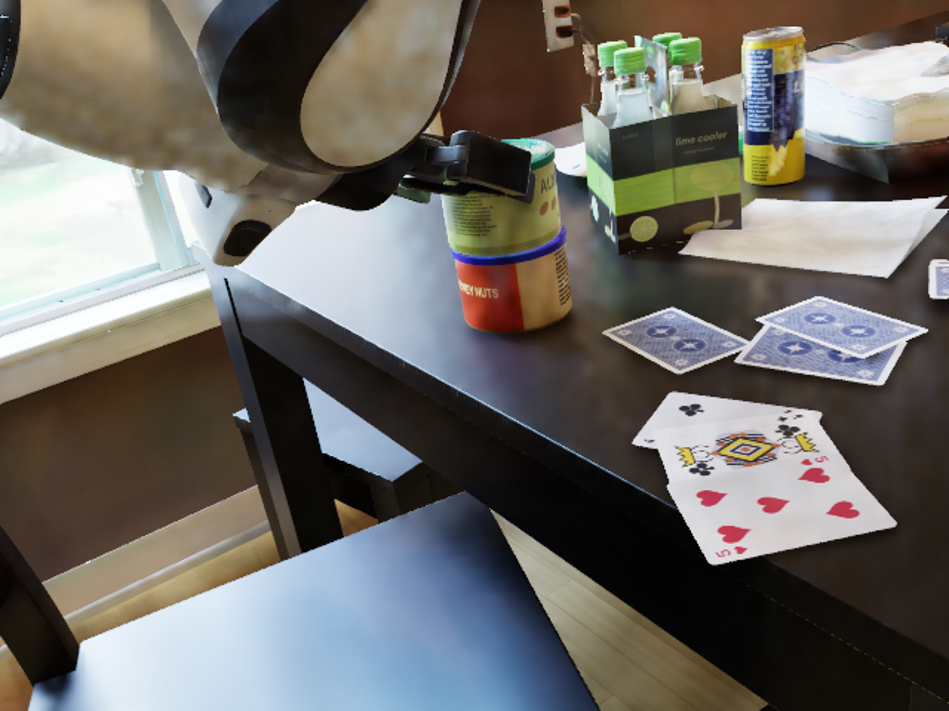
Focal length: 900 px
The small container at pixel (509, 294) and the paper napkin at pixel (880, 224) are 12.7 inches apart.
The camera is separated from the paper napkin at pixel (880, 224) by 29.0 inches.
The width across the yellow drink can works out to 2.2 inches.
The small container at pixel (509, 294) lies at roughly 25.7 inches from the camera.
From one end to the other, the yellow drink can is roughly 5.9 inches.
